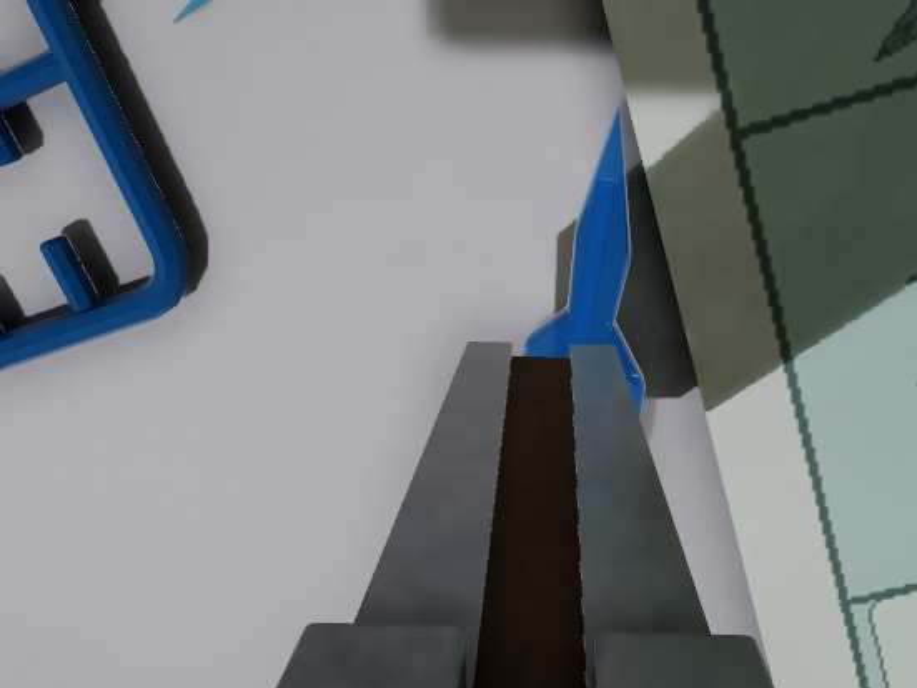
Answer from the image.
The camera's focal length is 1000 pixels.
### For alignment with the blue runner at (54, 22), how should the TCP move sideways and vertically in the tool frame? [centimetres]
Left by 4.1 cm / up by 3.3 cm.

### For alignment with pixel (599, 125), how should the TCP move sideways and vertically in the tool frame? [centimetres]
Right by 0.5 cm / up by 2.4 cm.

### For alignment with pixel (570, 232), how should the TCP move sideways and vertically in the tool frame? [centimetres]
Right by 0.3 cm / up by 1.4 cm.

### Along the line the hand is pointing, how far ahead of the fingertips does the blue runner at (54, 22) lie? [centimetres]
1.0 cm.

